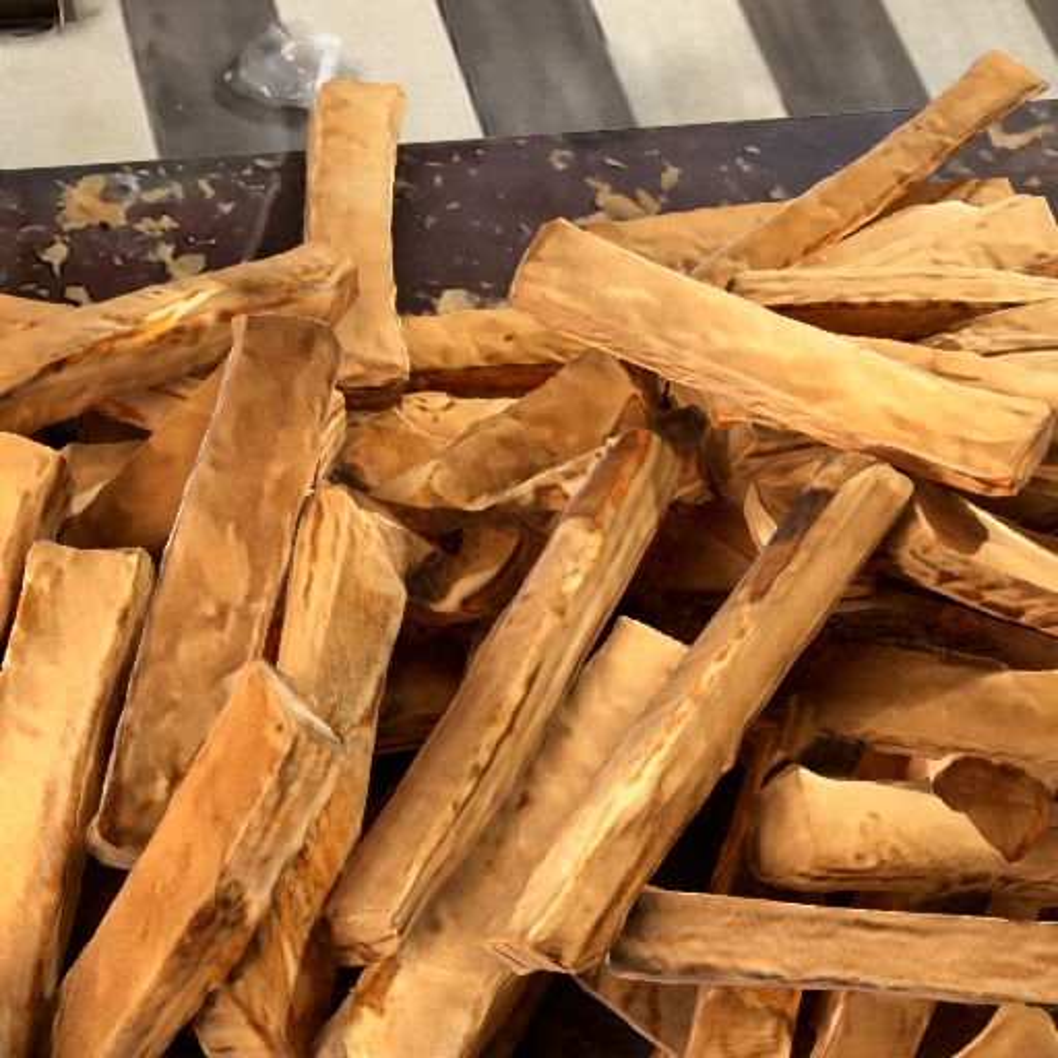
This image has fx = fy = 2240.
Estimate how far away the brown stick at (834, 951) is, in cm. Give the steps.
Physical span ≈ 2.4 cm
Endpoints: (831, 989), (838, 907)
Span in pixels = sqrt((838 - 831)^2 + (989 - 907)^2) = 82 px
Distance from the camera = focal length * physical span / span in pixels = 2240 * 2.4 / 82 = 65.6 cm
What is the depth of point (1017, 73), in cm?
91.0
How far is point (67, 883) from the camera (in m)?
0.665
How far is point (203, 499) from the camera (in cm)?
69.3
